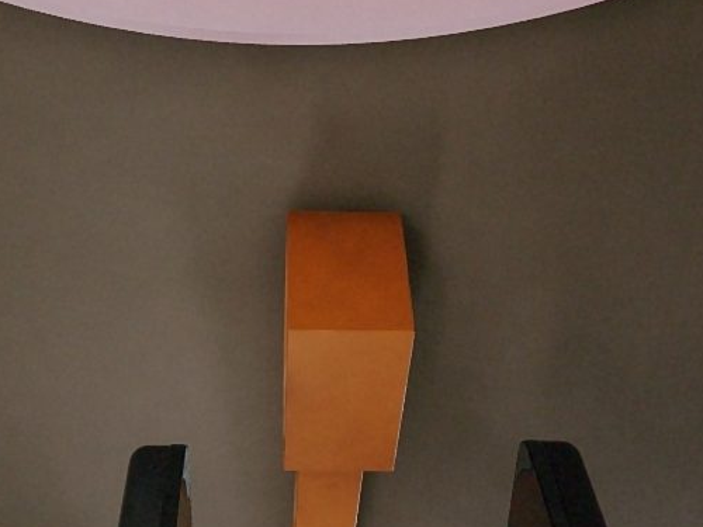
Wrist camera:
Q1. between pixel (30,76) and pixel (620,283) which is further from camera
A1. Pixel (620,283).

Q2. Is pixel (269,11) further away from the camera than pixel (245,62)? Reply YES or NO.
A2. NO.

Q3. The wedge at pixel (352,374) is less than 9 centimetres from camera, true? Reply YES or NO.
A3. NO.

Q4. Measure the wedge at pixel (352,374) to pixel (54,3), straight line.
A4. Around 6.9 centimetres.

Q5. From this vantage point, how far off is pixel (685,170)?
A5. Around 16.4 centimetres.

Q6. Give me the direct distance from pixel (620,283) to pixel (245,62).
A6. Around 7.6 centimetres.

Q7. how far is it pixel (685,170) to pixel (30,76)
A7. Around 9.9 centimetres.

